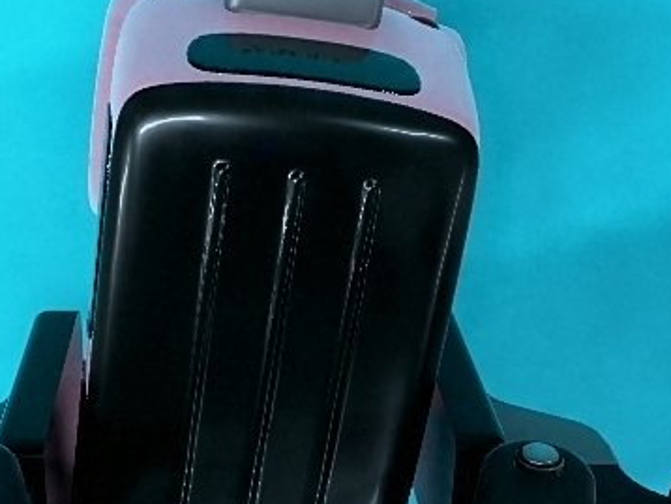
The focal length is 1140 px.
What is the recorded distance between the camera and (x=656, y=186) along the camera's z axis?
0.689ft

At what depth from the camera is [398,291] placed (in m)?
0.128

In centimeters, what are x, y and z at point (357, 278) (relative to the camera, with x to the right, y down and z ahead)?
(0.2, 0.3, 12.6)

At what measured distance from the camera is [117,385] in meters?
0.130

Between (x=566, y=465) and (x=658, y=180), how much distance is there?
0.319ft

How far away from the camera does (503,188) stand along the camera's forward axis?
0.208 metres

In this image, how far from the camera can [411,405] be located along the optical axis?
0.134 m

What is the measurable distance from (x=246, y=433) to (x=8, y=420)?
28 mm

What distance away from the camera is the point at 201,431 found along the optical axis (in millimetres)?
132

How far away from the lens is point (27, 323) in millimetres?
212

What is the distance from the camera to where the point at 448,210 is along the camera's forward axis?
0.126m

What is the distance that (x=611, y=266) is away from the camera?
8.50 inches

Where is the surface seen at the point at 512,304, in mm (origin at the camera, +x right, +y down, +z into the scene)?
(33, 10, 218)

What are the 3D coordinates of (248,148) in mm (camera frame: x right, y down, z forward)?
(-9, -11, 120)

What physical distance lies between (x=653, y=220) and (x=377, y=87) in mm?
103
